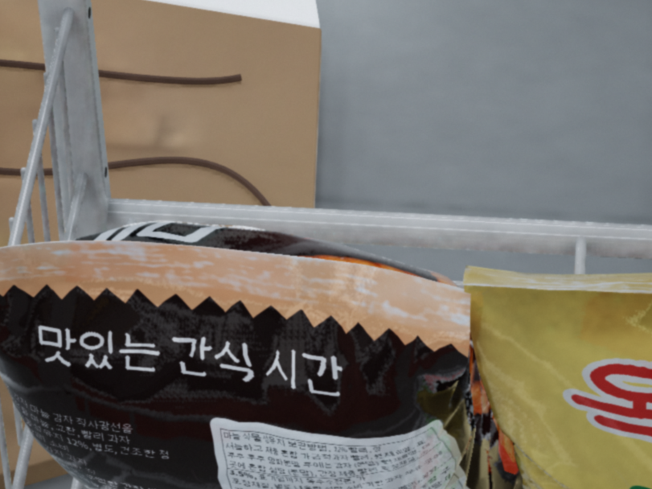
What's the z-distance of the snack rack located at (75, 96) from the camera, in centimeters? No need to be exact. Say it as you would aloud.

One hundred two centimetres

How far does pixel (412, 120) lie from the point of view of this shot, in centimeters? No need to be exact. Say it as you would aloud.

Two hundred forty-nine centimetres

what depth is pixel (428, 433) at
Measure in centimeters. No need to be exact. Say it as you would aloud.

Eighty-one centimetres

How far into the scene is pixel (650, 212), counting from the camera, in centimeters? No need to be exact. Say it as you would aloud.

Two hundred forty centimetres

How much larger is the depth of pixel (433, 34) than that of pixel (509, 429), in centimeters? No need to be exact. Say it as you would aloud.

One hundred seventy-five centimetres

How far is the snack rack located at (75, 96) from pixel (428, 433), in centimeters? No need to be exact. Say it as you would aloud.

Twenty-six centimetres

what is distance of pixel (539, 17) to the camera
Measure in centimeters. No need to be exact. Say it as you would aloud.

Two hundred fifty-nine centimetres

